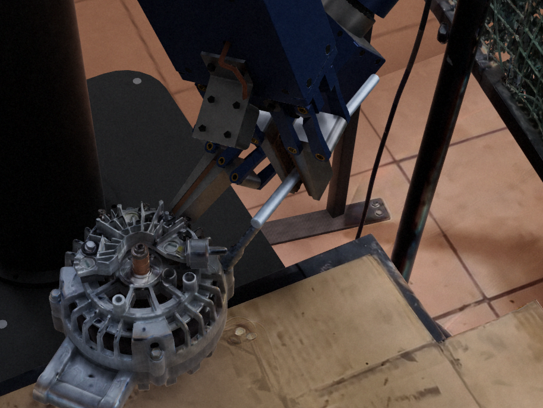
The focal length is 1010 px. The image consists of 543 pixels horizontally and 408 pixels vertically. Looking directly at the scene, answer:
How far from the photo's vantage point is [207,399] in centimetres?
82.6

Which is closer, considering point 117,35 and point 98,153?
point 98,153

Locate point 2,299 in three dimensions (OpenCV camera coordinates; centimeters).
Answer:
(-32.6, 11.6, 122.6)

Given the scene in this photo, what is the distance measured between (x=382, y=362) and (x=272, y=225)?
37.17 inches

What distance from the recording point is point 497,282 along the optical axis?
1.739 metres

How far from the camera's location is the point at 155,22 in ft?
1.711

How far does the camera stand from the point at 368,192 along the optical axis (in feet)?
4.411

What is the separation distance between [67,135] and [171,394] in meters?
0.374

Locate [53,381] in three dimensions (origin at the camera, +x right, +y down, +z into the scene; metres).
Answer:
(-0.159, 0.130, 0.741)

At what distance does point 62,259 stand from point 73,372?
49.5 centimetres

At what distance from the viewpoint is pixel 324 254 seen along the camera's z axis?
92.5 centimetres

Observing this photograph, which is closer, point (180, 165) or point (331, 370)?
point (331, 370)

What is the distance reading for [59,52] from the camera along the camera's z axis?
1003 mm

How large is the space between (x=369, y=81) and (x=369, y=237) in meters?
0.284

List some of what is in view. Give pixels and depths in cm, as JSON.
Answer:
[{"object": "grey alternator housing", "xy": [174, 300], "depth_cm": 74.2}, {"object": "black cable", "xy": [368, 198], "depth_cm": 135.9}]

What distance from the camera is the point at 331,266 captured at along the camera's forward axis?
3.010 ft

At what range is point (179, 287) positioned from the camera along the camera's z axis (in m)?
0.771

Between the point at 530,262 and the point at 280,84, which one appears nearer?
the point at 280,84
